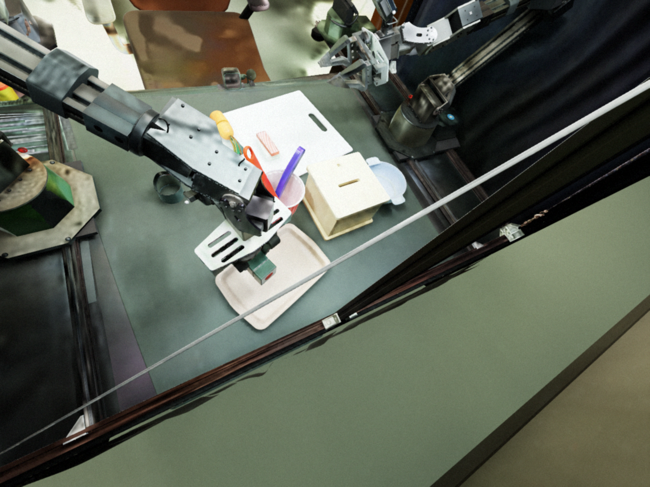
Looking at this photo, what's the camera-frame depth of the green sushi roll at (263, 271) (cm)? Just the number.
47.6

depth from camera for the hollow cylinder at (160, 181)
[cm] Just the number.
60.1

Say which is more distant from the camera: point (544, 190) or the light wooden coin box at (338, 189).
light wooden coin box at (338, 189)

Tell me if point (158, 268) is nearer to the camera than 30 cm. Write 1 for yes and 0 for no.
0

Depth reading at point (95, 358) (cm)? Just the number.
45.4

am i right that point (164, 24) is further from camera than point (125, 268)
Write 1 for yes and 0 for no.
1

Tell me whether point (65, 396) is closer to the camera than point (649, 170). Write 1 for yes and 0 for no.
1

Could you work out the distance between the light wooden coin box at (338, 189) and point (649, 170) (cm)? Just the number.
61.8

